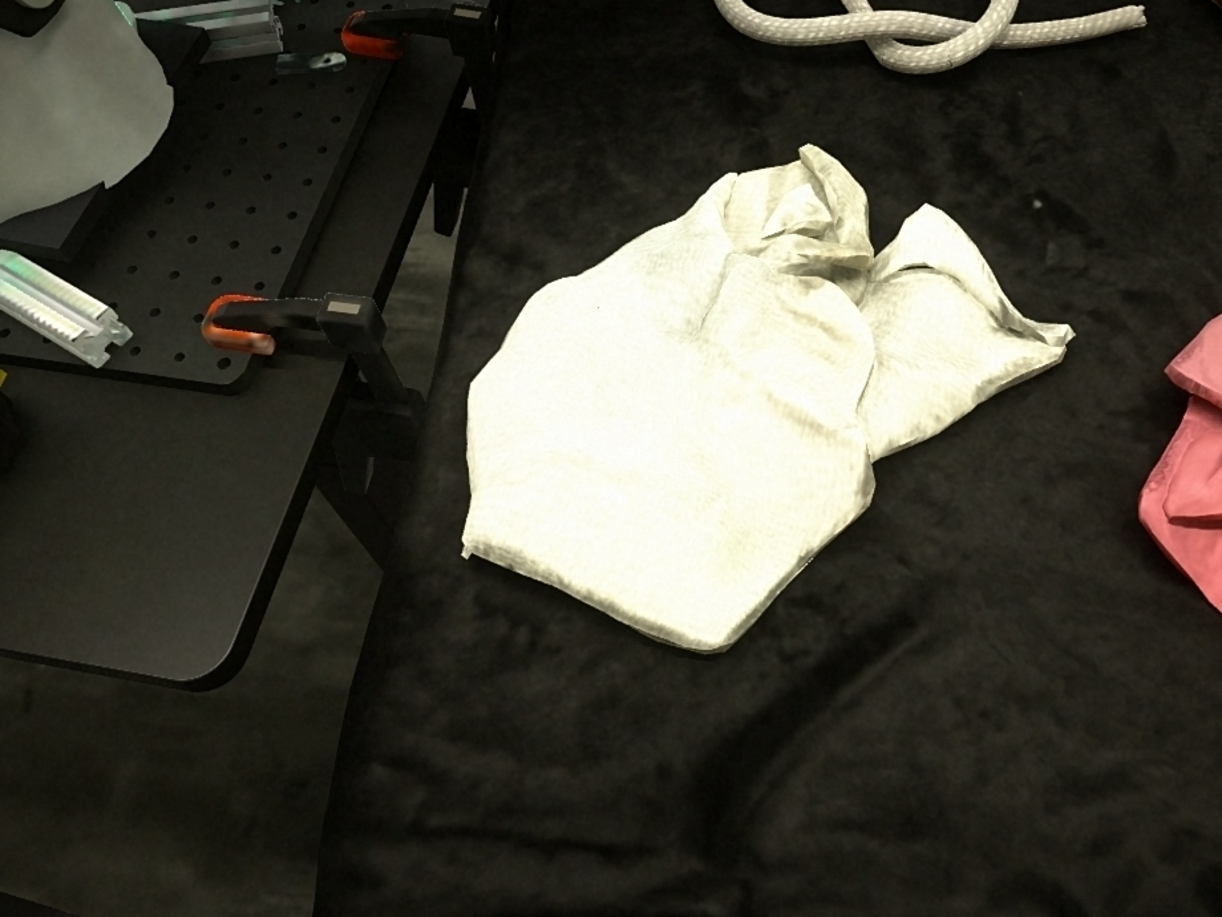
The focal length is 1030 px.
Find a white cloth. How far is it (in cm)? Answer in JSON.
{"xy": [716, 477], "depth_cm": 38.0}
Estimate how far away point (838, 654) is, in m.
0.381
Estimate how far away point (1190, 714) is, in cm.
37.0
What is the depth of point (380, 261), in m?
0.592
